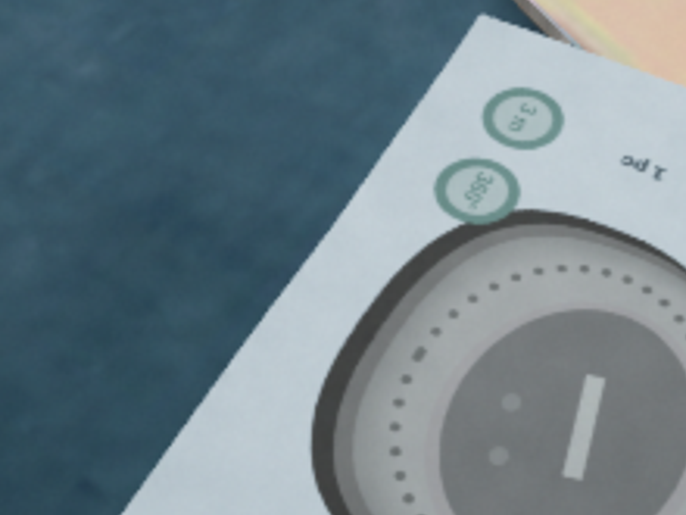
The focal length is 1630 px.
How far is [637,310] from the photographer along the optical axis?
1.056 feet

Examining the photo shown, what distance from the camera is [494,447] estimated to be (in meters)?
0.30

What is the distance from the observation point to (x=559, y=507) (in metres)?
0.29

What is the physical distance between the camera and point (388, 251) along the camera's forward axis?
333 mm

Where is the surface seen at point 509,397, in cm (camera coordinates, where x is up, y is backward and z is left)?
(-2.7, -30.9, -3.2)

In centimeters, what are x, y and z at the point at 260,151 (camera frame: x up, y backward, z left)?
(3.2, -48.6, 2.5)

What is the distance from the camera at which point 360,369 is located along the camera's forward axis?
0.31m

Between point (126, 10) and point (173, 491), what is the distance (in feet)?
0.87

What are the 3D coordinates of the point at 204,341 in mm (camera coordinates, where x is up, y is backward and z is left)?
(-23, -440, 37)

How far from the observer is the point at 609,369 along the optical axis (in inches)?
12.31

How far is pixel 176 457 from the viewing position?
0.30 metres

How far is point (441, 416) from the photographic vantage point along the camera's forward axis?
307mm

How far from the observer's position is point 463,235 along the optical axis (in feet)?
1.10
